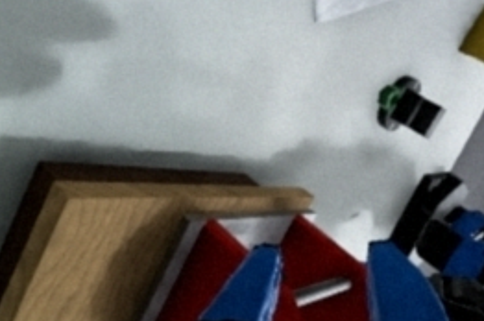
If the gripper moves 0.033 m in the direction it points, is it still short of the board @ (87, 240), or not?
no
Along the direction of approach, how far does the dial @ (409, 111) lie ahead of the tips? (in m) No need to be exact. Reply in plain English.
The dial @ (409, 111): 0.19 m.
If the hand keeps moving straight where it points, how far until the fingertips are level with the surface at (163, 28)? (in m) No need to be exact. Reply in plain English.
Roughly 0.07 m ahead of the tips.
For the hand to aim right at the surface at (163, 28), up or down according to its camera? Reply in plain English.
Shift up.
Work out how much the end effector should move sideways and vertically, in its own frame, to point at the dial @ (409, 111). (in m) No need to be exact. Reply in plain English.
The sideways and vertical offset from the gripper's axis to the dial @ (409, 111) is 0.06 m right and 0.05 m down.
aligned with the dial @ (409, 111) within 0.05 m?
no
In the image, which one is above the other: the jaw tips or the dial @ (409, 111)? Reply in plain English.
The dial @ (409, 111) appears above the jaw tips in the image.
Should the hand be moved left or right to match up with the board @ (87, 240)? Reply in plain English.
Left for the board @ (87, 240).
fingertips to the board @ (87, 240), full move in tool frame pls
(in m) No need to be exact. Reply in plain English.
You'd move 0.08 m left, 0.01 m down and 0.02 m forward.
